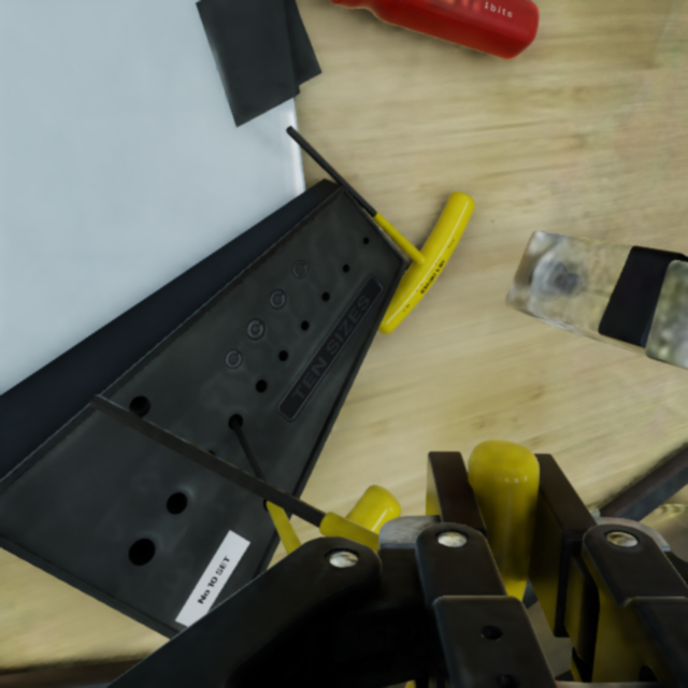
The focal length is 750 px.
- point 145,414 depth value: 29.2 cm
- the yellow wrench @ 446,240 depth (from camera): 36.9 cm
- distance between point 588,174 and the yellow wrench @ 446,240: 10.9 cm
- point 435,639 / point 326,583 distance: 1.9 cm
- camera-nearest of point 212,590 and point 589,24: Point 212,590
- closer one (point 588,174, point 435,639): Point 435,639
